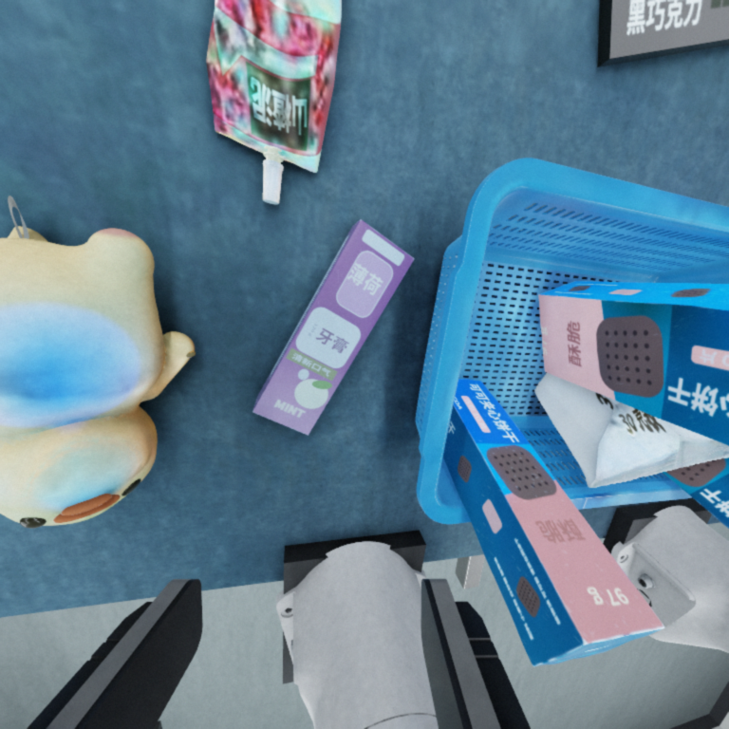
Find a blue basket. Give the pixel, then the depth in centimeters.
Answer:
[700,252], 26.7 centimeters

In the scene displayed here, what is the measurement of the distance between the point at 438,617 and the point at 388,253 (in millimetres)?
228

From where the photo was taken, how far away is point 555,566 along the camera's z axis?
0.167m

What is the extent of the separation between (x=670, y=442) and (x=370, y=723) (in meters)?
0.333

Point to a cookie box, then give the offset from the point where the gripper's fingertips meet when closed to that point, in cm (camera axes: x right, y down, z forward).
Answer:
(582, 616), offset (12.6, 5.5, 6.1)

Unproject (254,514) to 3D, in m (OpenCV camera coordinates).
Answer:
(-0.121, 0.167, 0.326)

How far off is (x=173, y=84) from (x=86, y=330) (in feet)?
0.616

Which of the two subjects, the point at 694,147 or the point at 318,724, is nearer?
the point at 318,724

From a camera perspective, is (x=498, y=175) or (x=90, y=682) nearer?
(x=90, y=682)

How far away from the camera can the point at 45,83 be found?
0.644ft

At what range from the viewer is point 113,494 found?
197 millimetres

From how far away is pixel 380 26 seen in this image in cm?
22.6

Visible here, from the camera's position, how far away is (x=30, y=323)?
0.147 meters

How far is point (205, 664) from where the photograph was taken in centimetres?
135.3

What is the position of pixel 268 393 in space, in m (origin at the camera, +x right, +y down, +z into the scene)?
(-0.083, 0.025, 0.253)

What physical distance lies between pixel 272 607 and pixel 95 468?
1588mm

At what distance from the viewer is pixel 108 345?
173 millimetres

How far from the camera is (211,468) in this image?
29.9 centimetres

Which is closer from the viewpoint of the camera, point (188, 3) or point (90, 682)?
point (90, 682)

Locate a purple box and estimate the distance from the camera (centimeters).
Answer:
(336, 331), 25.1 centimeters

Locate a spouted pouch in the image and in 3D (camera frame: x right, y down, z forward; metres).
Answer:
(277, 98), at (-0.061, -0.187, 0.206)
